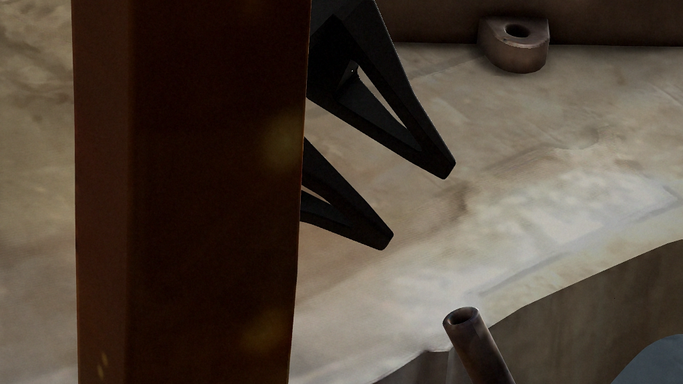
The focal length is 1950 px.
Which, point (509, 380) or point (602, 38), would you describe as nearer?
point (509, 380)

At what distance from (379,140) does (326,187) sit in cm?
6.1

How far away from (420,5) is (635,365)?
43.4cm

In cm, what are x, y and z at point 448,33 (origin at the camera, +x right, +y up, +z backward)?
(5.8, 8.6, -104.8)

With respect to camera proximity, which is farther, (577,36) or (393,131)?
(577,36)

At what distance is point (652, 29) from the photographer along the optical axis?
3.478 ft

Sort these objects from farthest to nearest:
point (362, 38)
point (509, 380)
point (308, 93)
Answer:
1. point (308, 93)
2. point (362, 38)
3. point (509, 380)

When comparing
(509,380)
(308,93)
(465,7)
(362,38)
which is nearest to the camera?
(509,380)

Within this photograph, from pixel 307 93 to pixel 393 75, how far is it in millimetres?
61

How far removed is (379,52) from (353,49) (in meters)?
0.01

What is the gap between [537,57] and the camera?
102.7cm

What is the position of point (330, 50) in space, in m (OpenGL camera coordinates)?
(-0.004, 0.058, -0.792)

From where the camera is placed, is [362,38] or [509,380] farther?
[362,38]

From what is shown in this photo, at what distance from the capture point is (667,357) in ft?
4.54

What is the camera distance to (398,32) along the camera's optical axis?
1.04 metres

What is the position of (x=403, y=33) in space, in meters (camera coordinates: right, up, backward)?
(0.033, 0.085, -1.046)

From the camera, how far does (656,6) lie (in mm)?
1052

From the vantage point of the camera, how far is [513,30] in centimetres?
104.2

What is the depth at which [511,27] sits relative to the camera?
40.98 inches

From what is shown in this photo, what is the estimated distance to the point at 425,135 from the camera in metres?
0.79

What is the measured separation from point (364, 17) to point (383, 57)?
0.02 m

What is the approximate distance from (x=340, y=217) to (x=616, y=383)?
61.7 cm

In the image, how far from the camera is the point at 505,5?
41.05 inches
